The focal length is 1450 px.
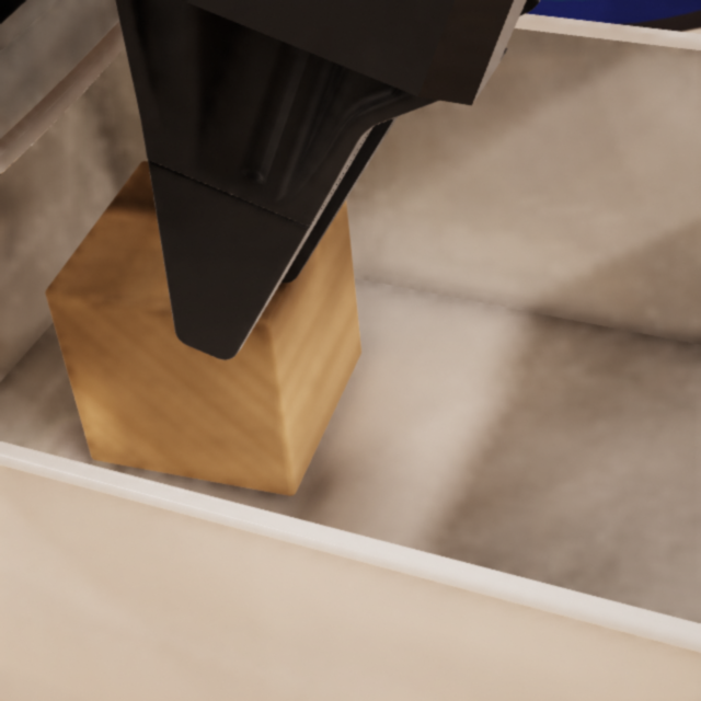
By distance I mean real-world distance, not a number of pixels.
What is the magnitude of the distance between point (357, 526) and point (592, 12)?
25.6 centimetres

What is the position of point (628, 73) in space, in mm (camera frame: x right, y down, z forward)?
(59, -59, 307)

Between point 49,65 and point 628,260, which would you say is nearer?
point 49,65

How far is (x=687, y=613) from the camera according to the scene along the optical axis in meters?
0.284

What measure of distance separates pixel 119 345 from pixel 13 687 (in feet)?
0.238

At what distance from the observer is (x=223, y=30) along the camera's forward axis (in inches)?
8.62

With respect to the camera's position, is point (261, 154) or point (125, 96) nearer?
point (261, 154)

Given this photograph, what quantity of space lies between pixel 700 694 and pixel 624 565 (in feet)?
0.344

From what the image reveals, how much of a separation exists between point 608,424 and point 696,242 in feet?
0.149

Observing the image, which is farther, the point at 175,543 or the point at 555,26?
the point at 555,26

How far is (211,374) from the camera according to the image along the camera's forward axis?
0.981 feet

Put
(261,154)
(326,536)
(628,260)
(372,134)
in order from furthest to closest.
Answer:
(628,260), (372,134), (261,154), (326,536)

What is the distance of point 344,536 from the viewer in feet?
0.655

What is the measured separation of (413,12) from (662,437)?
18.6 centimetres

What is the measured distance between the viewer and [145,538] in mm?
220

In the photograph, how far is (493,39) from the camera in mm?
159

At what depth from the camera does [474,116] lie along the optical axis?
32.9 cm

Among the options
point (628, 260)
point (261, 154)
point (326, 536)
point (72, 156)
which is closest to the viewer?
point (326, 536)

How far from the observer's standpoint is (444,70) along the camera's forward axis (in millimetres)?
158

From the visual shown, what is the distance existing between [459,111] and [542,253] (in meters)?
0.041

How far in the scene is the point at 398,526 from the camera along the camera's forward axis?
308 millimetres

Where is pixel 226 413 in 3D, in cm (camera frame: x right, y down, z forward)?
(-2.6, 1.3, 30.6)

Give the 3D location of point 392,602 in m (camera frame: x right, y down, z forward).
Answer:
(0.006, 0.036, 0.205)
